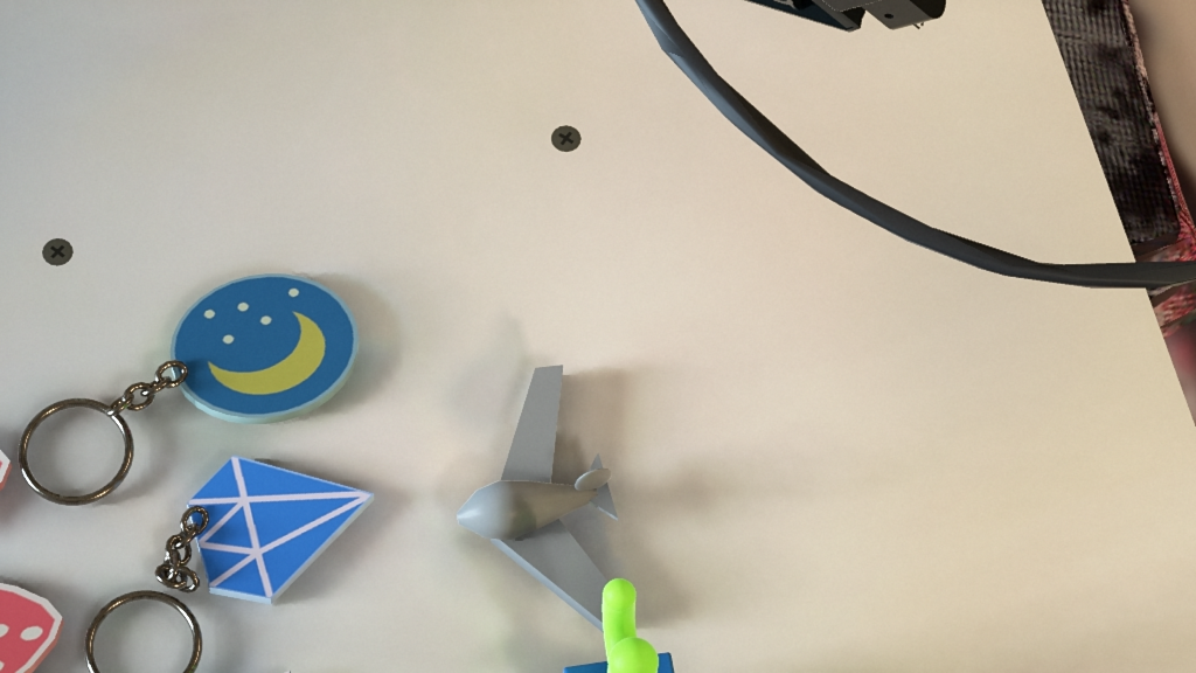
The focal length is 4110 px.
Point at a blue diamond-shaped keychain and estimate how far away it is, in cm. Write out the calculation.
Pixel: (257, 512)
Opposite edges: (246, 599), (282, 468)
Size in the image = sqrt((282 - 246)^2 + (599 - 468)^2) = 136 px
Real size ≈ 3.6 cm
Depth = focal length * real size / size in the image = 4110 * 3.6 / 136 = 108.8 cm
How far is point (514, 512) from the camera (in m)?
1.04
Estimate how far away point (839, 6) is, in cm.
100.7
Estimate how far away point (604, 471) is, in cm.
103.7
